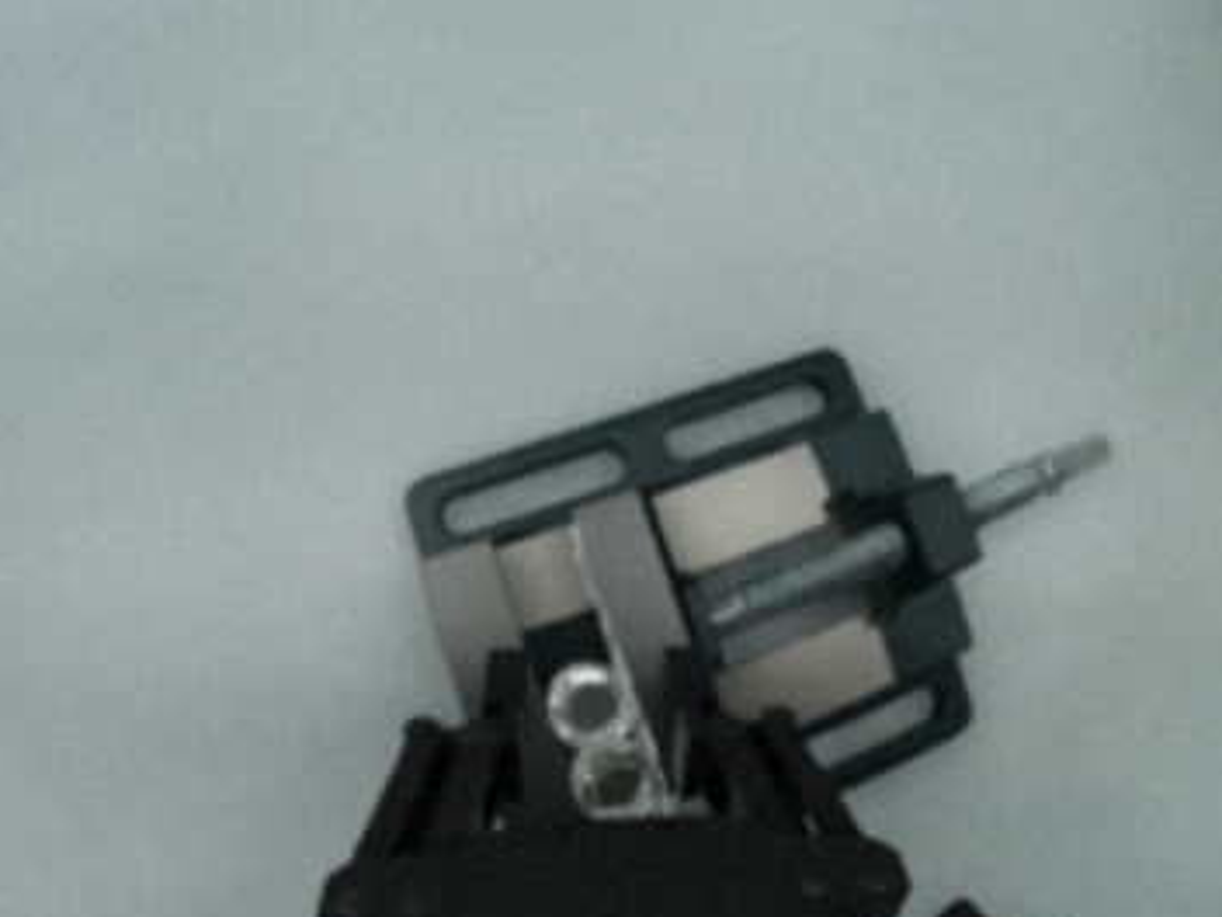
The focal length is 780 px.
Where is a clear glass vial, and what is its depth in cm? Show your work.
Pixel: (591, 689)
Edge pixels: (549, 706), (634, 706)
Apparent size = 634 - 549 = 85 px
Actual size ≈ 2.0 cm
Depth = focal length * actual size / apparent size = 780 * 2.0 / 85 = 18.4 cm
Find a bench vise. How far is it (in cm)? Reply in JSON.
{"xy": [817, 456], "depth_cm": 22.4}
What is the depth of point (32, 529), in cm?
24.6
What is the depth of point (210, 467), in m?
0.250
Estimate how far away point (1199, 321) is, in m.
0.257
